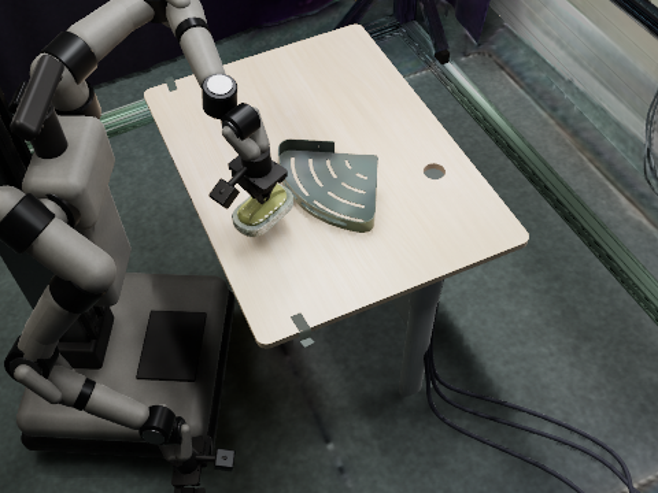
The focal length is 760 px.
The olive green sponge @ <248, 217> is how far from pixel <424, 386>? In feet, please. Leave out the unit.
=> 2.8
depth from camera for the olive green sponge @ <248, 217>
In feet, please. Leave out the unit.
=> 4.8
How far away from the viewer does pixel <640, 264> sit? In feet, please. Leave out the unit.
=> 7.3
